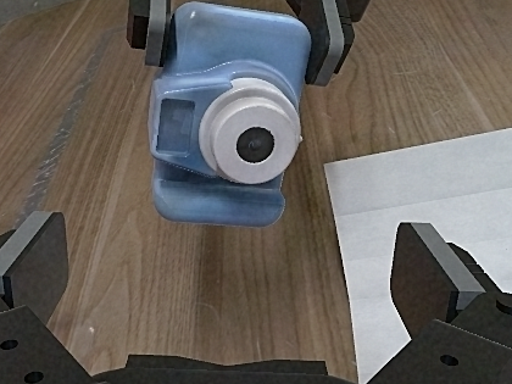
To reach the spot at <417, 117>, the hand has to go right.
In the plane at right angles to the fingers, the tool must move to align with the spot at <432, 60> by 16.6 centimeters to the right and 0.4 centimeters up.
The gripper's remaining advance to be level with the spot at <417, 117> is 28.2 centimeters.
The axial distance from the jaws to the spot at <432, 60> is 35.6 centimeters.
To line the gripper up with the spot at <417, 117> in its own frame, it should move 13.6 centimeters to the right and 2.8 centimeters down.
